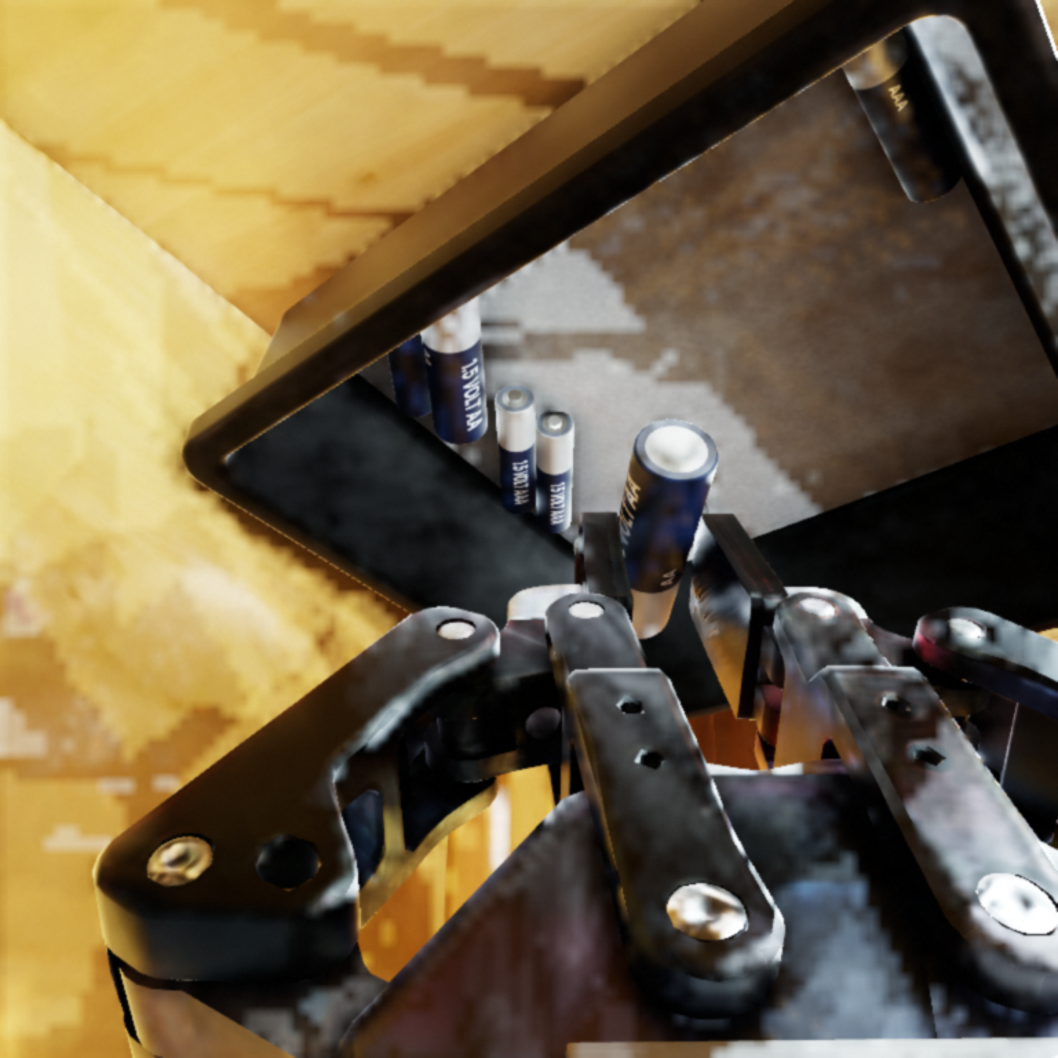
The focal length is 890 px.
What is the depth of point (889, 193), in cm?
18.0
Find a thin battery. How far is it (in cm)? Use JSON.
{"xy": [890, 70], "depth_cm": 15.1}
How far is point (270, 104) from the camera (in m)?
0.179
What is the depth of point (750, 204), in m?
0.184
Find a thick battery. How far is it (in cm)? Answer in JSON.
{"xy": [672, 482], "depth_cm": 14.1}
